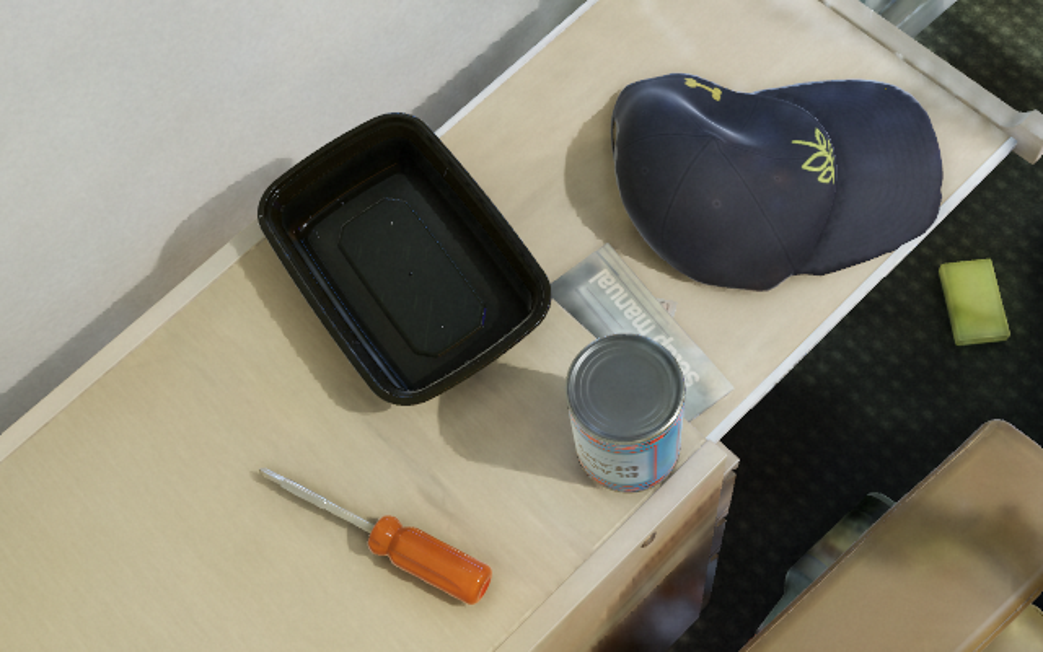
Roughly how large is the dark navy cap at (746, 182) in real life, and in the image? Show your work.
Physical size ≈ 25.1 cm
Edge pixels: (616, 178), (939, 190)
Size in pixels = √((939 - 616)² + (190 - 178)²) = 323 px
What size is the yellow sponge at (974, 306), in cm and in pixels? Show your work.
Physical size ≈ 11.7 cm
Edge pixels: (964, 260), (983, 343)
Size in pixels = √((983 - 964)² + (343 - 260)²) = 85 px
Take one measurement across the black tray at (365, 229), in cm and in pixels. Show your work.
Physical size ≈ 15.4 cm
Edge pixels: (318, 318), (487, 195)
Size in pixels = √((487 - 318)² + (318 - 195)²) = 209 px
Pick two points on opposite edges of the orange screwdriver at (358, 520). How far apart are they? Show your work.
Physical size ≈ 18.9 cm
Edge pixels: (259, 467), (487, 589)
Size in pixels = √((487 - 259)² + (589 - 467)²) = 259 px
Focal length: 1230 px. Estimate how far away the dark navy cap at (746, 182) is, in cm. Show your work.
Distance = focal length × physical size / size in pixels = 1230 × 25.1 / 323 = 95.6 cm
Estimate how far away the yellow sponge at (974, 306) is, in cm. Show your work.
Distance = focal length × physical size / size in pixels = 1230 × 11.7 / 85 = 169.3 cm
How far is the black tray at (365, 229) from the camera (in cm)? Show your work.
Distance = focal length × physical size / size in pixels = 1230 × 15.4 / 209 = 90.6 cm
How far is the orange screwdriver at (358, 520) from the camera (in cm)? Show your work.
Distance = focal length × physical size / size in pixels = 1230 × 18.9 / 259 = 89.8 cm
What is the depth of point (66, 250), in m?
1.000
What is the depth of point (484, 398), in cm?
90.3
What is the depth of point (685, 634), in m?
1.537
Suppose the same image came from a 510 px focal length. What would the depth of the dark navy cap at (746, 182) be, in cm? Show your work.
Distance = focal length × physical size / size in pixels = 510 × 25.1 / 323 = 39.6 cm
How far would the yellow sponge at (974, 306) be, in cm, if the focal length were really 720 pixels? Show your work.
Distance = focal length × physical size / size in pixels = 720 × 11.7 / 85 = 99.1 cm
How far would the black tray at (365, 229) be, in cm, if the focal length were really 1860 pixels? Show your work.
Distance = focal length × physical size / size in pixels = 1860 × 15.4 / 209 = 137.1 cm
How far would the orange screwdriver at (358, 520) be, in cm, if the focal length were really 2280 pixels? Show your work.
Distance = focal length × physical size / size in pixels = 2280 × 18.9 / 259 = 166.4 cm
